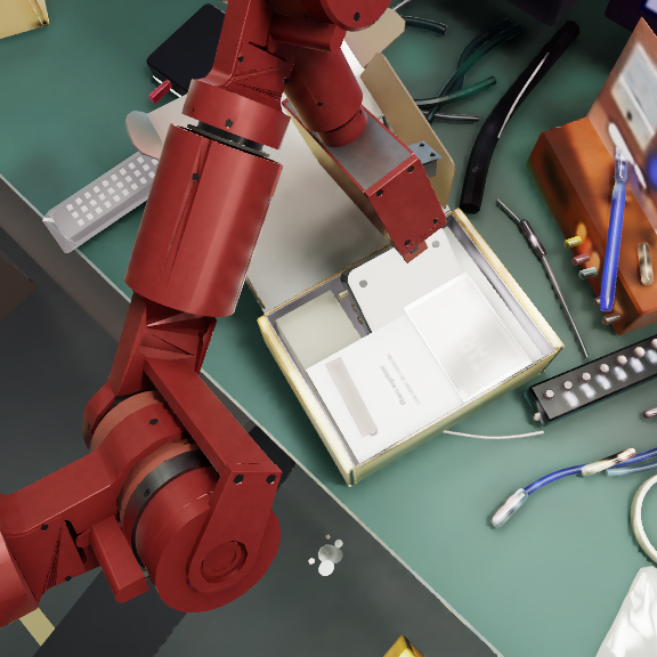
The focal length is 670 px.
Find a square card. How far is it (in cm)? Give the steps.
Location: (471, 335)
Endpoints: (433, 356), (498, 314)
Span in the image = √((498 - 433)² + (356 - 314)²) = 77 px
True span ≈ 7.1 cm
Depth = focal length · true span / span in the image = 670 · 7.1 / 77 = 61.8 cm
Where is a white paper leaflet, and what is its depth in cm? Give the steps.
Location: (380, 363)
Endpoints: (333, 416), (433, 358)
Span in the image = √((433 - 333)² + (416 - 358)²) = 116 px
True span ≈ 10.3 cm
Depth = focal length · true span / span in the image = 670 · 10.3 / 116 = 59.5 cm
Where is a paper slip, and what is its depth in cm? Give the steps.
Location: (368, 427)
Endpoints: (332, 360), (370, 433)
Span in the image = √((370 - 332)² + (433 - 360)²) = 82 px
True span ≈ 7.2 cm
Depth = focal length · true span / span in the image = 670 · 7.2 / 82 = 58.8 cm
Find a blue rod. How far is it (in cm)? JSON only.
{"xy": [610, 282], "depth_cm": 59.0}
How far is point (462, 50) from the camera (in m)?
0.761
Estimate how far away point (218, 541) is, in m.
0.311
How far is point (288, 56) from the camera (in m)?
0.368
